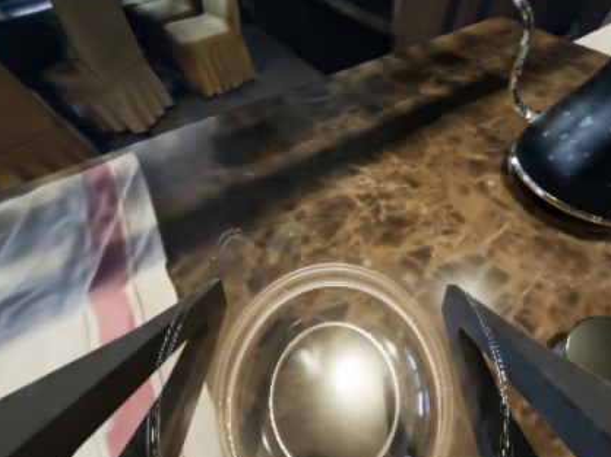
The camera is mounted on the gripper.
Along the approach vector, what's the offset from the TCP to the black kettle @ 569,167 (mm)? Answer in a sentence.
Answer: The approach depth from the fingertips to the black kettle @ 569,167 is about 179 mm.
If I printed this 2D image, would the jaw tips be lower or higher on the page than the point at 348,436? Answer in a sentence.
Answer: The jaw tips are higher in the 2D image.
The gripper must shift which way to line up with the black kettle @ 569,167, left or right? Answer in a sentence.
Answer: With the gripper as reference, the black kettle @ 569,167 sits to the right.
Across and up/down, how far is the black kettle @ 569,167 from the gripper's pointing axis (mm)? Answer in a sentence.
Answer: In the tool frame, pointing the fingers straight at the black kettle @ 569,167 calls for a shift of 225 mm right and 14 mm down.
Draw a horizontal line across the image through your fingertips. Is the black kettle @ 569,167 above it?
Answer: Yes.
